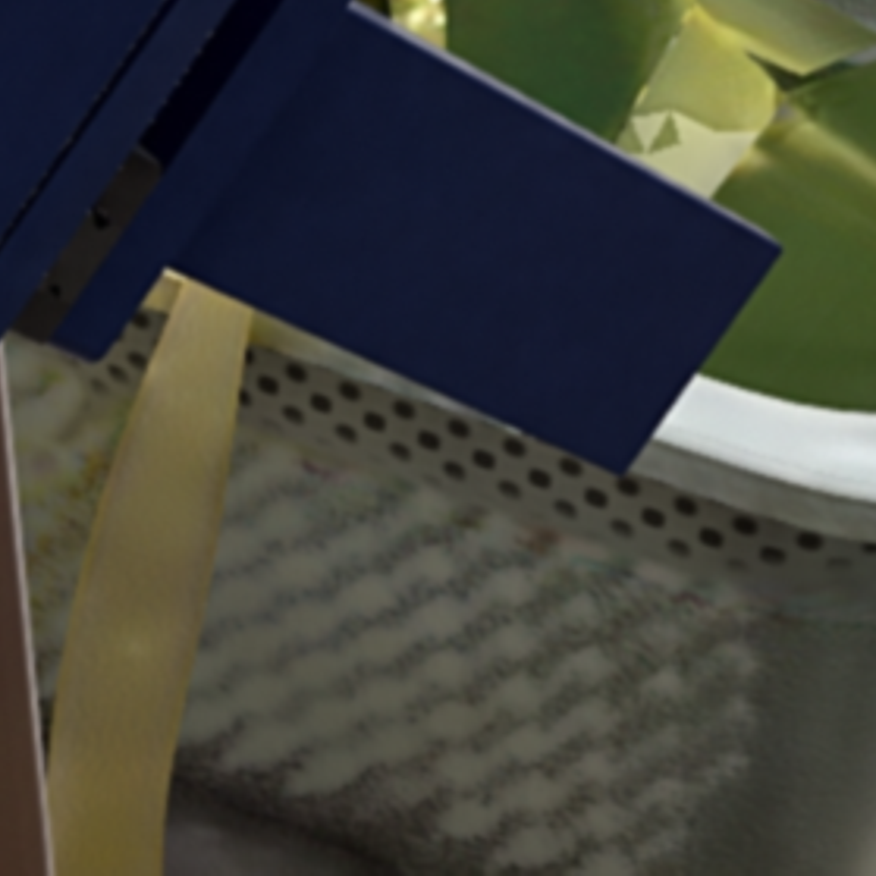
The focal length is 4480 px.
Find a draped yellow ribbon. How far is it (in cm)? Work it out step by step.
Pixel: (139, 682)
Opposite edges: (82, 570), (207, 591)
Size in the image = √((207 − 82)² + (591 − 570)²) = 127 px
True size ≈ 2.1 cm
Distance = focal length × true size / size in the image = 4480 × 2.1 / 127 = 74.1 cm
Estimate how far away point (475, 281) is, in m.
0.397
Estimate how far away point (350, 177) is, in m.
0.382
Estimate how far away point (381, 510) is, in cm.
79.8
